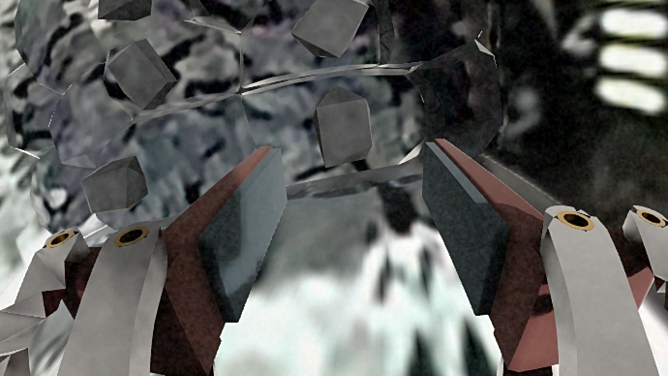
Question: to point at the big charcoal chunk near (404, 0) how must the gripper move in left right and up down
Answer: Shift it 0.03 metres to the right and 0.07 metres up.

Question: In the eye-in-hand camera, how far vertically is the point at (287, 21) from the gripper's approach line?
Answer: The point at (287, 21) is 0.06 metres up.

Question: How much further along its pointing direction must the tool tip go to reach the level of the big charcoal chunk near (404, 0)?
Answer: Something like 0.08 metres.

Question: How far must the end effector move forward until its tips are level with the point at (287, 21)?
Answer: 0.07 metres along the approach axis.

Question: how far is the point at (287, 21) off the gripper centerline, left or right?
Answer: 0.03 metres to the left or so.

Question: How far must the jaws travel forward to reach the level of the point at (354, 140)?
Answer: 0.05 metres ahead.

